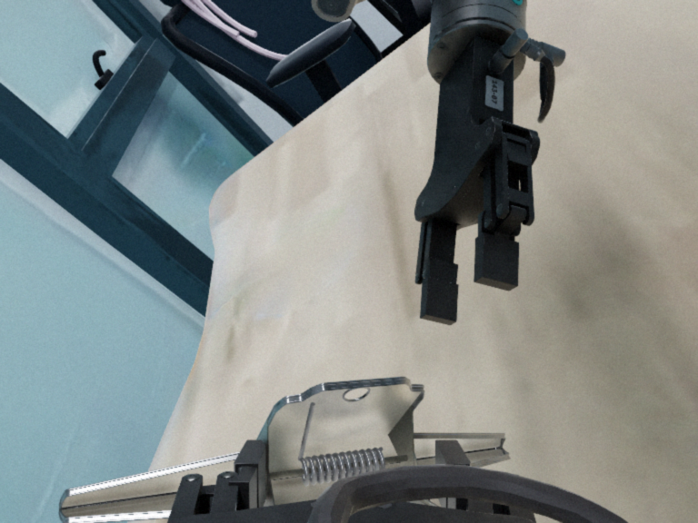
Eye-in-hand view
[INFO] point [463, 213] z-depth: 12 inches
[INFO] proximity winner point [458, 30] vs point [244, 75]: point [458, 30]
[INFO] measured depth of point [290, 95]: 63 inches
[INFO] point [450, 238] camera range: 13 inches
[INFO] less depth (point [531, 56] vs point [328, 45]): point [531, 56]
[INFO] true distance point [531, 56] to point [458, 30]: 2 inches
